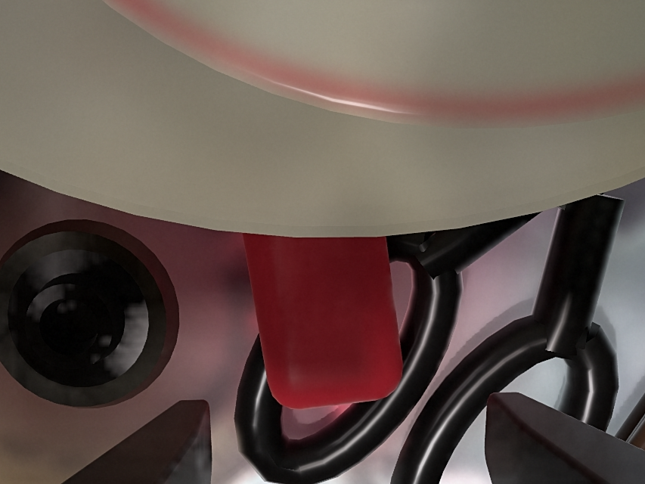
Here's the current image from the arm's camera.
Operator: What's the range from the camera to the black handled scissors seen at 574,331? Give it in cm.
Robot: Looking through the camera, the black handled scissors seen at 574,331 is about 15.0 cm away.
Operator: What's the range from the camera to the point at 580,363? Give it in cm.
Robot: Looking through the camera, the point at 580,363 is about 15.3 cm away.
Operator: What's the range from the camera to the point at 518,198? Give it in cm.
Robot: Looking through the camera, the point at 518,198 is about 9.1 cm away.
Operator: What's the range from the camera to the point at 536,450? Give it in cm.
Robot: Looking through the camera, the point at 536,450 is about 8.7 cm away.
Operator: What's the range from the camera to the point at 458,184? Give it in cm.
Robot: Looking through the camera, the point at 458,184 is about 9.4 cm away.
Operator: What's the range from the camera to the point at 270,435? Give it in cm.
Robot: Looking through the camera, the point at 270,435 is about 15.6 cm away.
